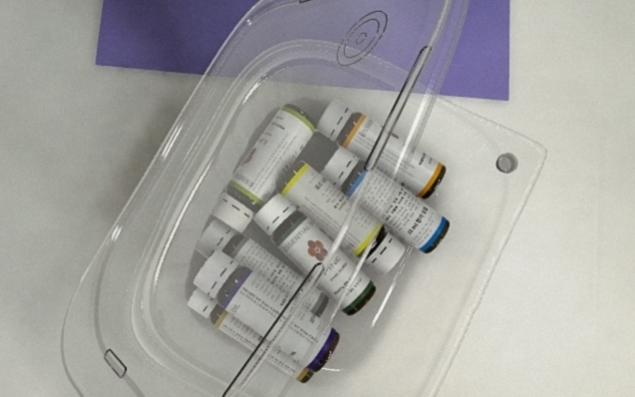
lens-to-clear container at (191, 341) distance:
5.1 inches
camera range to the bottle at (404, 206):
10.7 inches
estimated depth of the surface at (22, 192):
11.1 inches
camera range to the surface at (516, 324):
11.7 inches
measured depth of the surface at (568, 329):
11.8 inches
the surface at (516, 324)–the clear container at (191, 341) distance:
9.1 inches
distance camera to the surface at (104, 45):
11.6 inches
